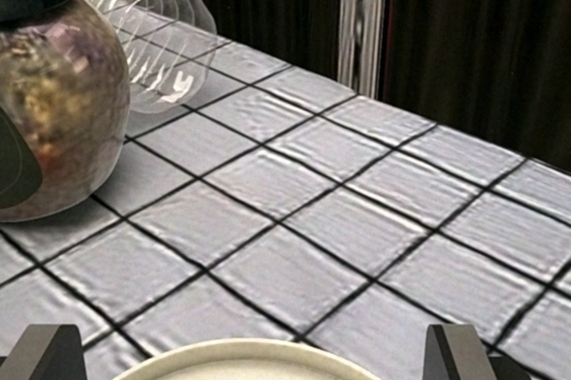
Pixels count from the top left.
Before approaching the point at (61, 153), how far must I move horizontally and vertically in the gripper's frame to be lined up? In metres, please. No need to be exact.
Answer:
left 0.08 metres / down 0.01 metres
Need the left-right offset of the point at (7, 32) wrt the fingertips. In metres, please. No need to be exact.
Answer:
left 0.09 metres
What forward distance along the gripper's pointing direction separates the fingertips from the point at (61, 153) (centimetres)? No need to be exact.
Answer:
about 14 centimetres
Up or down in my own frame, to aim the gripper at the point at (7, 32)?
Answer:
up
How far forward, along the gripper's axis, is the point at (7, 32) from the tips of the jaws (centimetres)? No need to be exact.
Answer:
about 14 centimetres
